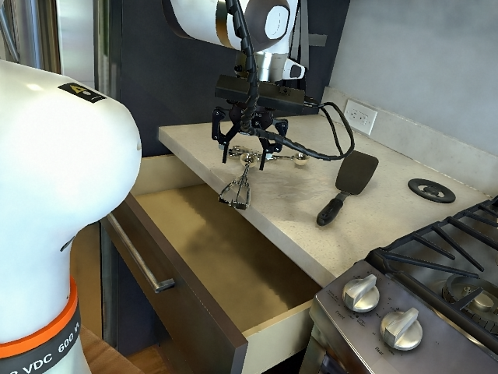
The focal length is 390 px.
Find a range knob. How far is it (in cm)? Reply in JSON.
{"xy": [400, 329], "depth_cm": 48.5}
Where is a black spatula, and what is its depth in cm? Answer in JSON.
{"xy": [357, 171], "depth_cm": 91.3}
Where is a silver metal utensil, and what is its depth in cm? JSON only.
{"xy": [249, 163], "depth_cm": 88.3}
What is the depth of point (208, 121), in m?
1.15
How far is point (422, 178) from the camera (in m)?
1.05
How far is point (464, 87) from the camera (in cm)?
103.1
